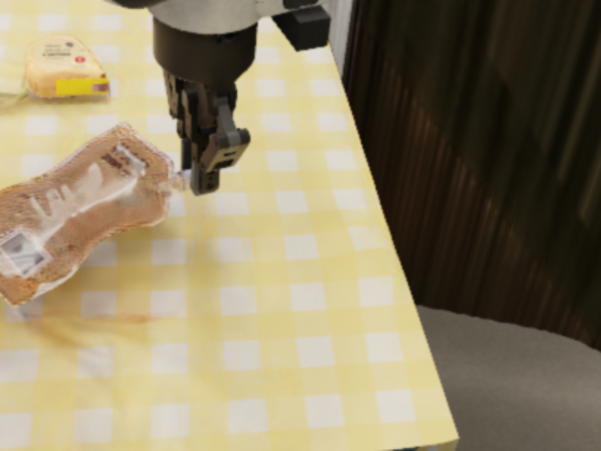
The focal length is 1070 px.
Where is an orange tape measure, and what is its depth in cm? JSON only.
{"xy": [62, 56], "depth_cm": 99.5}
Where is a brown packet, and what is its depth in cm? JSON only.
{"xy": [97, 189], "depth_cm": 84.0}
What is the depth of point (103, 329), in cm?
80.5
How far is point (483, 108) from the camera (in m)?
1.413
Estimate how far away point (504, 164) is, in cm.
147.0
